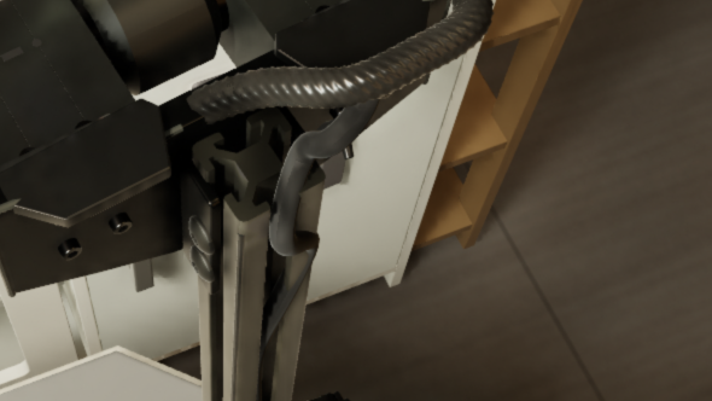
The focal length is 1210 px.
- shallower of the surface at (192, 153) and the surface at (582, 260): the surface at (192, 153)
- depth to the surface at (244, 128): 246 millimeters
- depth of the surface at (454, 300): 1120 millimeters
- the surface at (286, 201) observed depth: 233 millimeters
- closest between the surface at (420, 306) and the surface at (202, 343): the surface at (202, 343)
